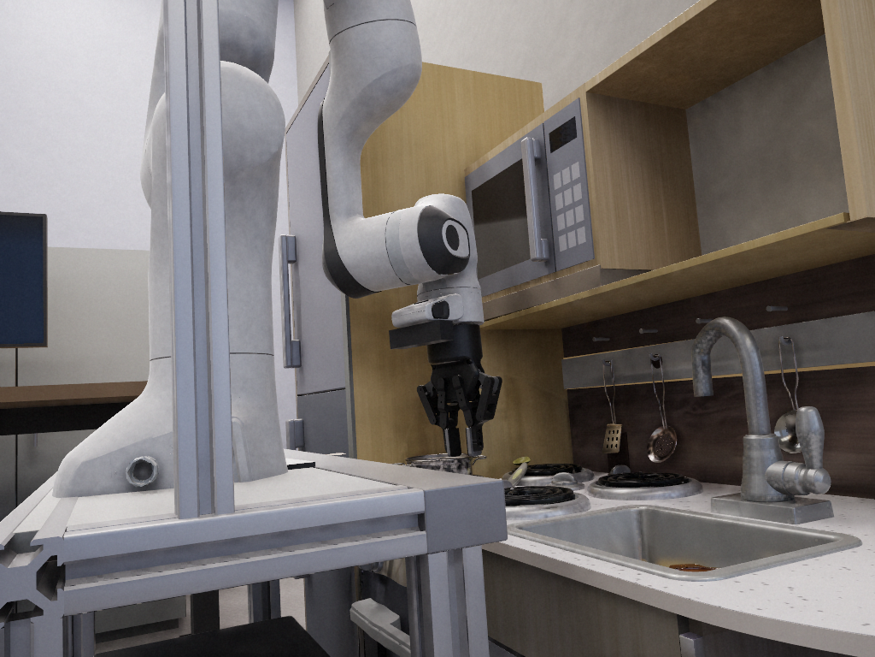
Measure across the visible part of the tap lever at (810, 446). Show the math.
Physical span ≈ 5.5 cm
Edge pixels: (810, 406), (810, 469)
Span in pixels = 469 - 406 = 63 px
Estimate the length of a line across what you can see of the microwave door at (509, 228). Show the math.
Physical span ≈ 20.2 cm
Edge pixels: (503, 149), (515, 285)
Span in pixels = sqrt((515 - 503)^2 + (285 - 149)^2) = 137 px
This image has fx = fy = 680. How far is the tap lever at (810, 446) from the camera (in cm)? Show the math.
Depth = focal length * physical span / span in pixels = 680 * 5.5 / 63 = 59.4 cm
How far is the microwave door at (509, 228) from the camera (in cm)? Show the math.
Depth = focal length * physical span / span in pixels = 680 * 20.2 / 137 = 100.3 cm
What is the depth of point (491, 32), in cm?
150.6
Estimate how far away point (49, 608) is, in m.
0.335
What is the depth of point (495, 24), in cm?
149.3
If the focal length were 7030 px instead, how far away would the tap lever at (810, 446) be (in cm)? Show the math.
Depth = focal length * physical span / span in pixels = 7030 * 5.5 / 63 = 613.7 cm
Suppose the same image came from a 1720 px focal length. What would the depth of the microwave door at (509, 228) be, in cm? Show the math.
Depth = focal length * physical span / span in pixels = 1720 * 20.2 / 137 = 253.6 cm
